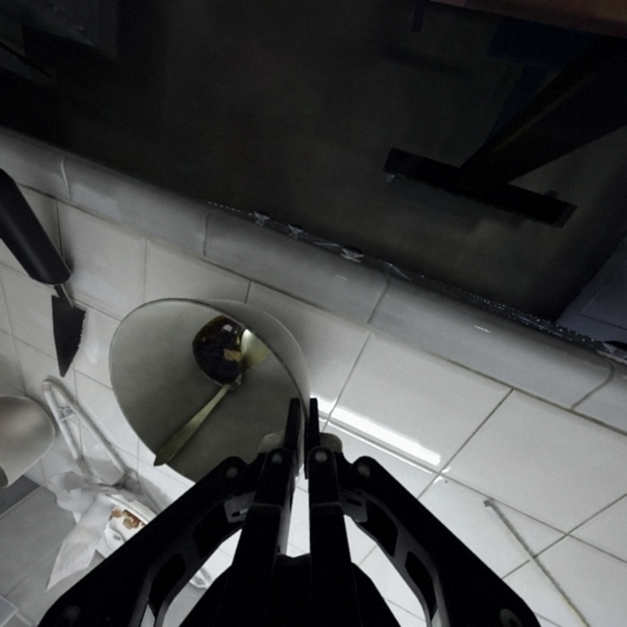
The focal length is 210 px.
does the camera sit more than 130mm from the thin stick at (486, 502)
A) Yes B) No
A)
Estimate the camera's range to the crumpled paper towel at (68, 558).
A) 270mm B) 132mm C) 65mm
A)
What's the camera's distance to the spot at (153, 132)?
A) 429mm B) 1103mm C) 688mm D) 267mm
B)
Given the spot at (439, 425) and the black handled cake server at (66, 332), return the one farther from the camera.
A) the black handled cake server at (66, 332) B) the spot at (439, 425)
A)
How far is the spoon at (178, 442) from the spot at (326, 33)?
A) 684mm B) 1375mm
B)
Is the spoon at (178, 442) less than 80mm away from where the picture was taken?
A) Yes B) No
B)
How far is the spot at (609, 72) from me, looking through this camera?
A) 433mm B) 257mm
B)
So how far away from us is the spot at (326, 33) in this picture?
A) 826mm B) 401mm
A)
